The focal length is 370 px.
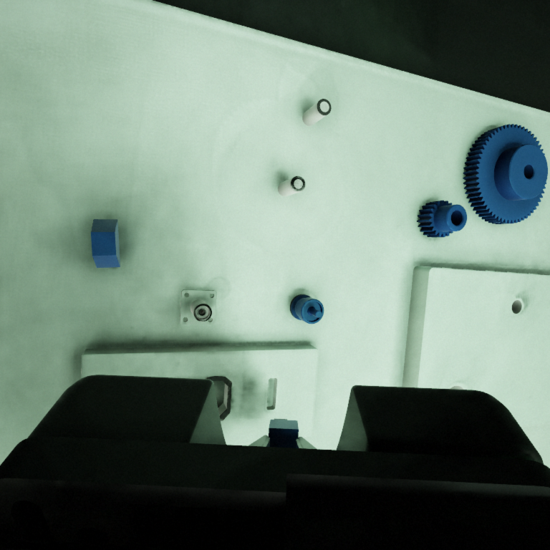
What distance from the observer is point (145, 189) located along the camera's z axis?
172mm

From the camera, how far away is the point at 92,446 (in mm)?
39

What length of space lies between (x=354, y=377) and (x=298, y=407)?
42mm

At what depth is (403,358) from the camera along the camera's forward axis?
0.231 meters

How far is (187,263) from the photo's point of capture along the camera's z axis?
0.182 m

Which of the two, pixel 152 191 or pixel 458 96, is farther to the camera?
pixel 458 96

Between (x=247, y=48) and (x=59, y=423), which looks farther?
(x=247, y=48)

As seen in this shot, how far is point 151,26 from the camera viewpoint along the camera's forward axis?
6.59 inches

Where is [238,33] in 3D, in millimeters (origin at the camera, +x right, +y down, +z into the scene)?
(-18, -119, 180)

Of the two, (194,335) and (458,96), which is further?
(458,96)

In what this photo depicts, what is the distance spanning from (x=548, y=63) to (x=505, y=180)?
0.111 meters

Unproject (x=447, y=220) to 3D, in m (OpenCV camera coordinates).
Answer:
(0.097, -0.031, 0.207)

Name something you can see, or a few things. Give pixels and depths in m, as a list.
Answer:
- large blue gear [505, 194]: 0.230 m
- small blue gear [441, 223]: 0.212 m
- small blue block [103, 228]: 0.149 m

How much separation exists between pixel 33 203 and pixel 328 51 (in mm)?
164

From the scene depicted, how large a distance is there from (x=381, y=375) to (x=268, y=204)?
12.5cm

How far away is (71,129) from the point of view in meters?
0.160

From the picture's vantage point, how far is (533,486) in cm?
3.6

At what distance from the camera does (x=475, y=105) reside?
9.16 inches
